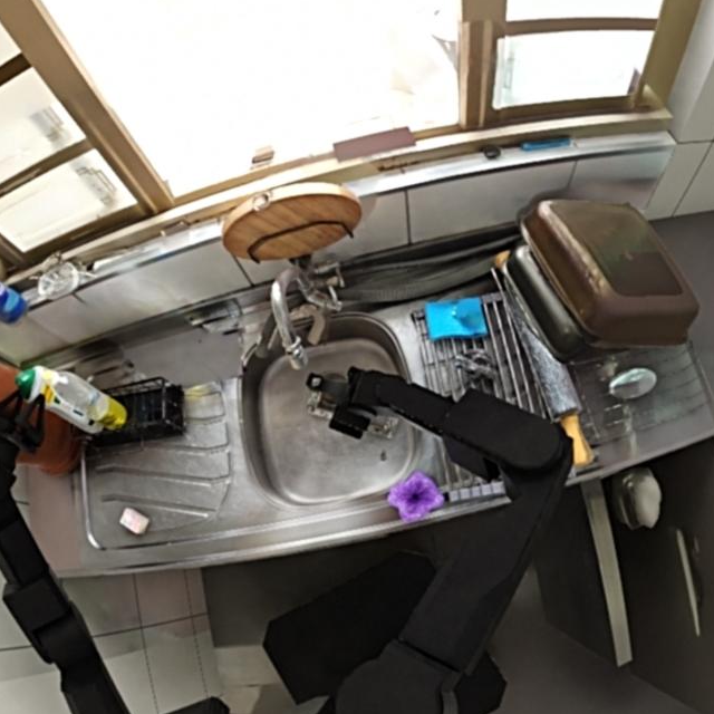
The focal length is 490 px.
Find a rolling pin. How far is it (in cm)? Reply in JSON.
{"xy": [559, 409], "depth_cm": 75.6}
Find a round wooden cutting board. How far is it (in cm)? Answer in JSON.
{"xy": [275, 206], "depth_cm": 66.3}
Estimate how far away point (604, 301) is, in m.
0.68
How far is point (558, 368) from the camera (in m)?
0.77
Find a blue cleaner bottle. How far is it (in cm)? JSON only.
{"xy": [13, 307], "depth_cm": 78.9}
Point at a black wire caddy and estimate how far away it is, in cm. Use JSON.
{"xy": [160, 411], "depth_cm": 96.5}
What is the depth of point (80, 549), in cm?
88.3
